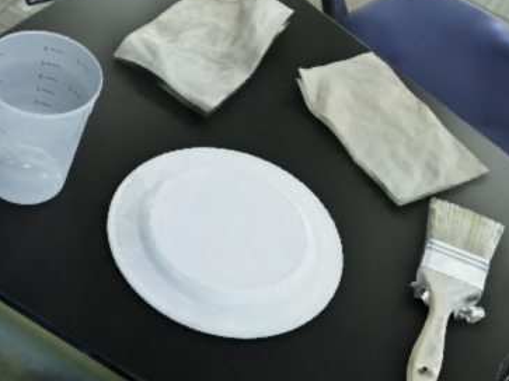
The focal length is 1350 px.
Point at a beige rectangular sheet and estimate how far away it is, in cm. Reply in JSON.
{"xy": [218, 63], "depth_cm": 122.9}
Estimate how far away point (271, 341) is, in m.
1.011
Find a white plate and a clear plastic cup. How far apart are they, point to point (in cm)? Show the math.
White plate: pixel (215, 212), depth ≈ 107.8 cm
Clear plastic cup: pixel (37, 154), depth ≈ 101.5 cm
Offset in the image plane ≈ 14.5 cm
Depth offset = 107.8 − 101.5 = 6.3 cm
Total distance = √(offset in the image plane² + depth offset²) = √(14.5² + 6.3²) = 15.8 cm
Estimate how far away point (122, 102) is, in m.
1.171
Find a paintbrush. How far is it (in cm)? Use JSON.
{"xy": [462, 230], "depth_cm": 111.5}
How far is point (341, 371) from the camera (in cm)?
100.2
